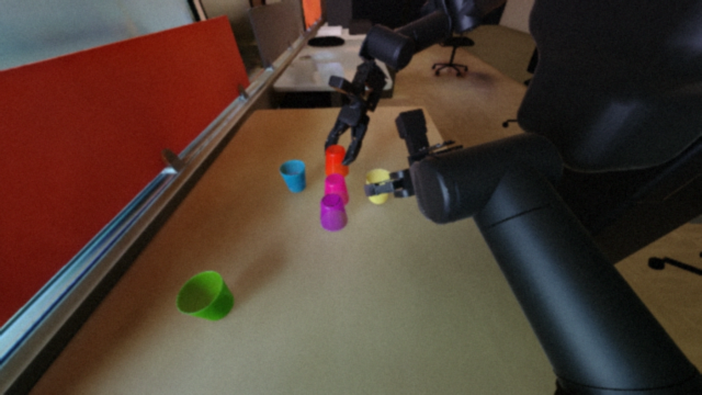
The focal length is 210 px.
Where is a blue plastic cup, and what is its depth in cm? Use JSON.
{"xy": [297, 181], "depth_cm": 65.5}
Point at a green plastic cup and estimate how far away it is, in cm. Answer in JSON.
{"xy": [199, 296], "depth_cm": 43.5}
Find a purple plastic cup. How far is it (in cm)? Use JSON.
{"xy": [330, 205], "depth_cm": 53.6}
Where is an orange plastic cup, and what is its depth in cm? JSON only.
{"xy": [338, 155], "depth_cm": 61.9}
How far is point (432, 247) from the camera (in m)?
0.540
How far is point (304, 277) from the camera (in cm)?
49.6
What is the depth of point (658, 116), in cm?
22.6
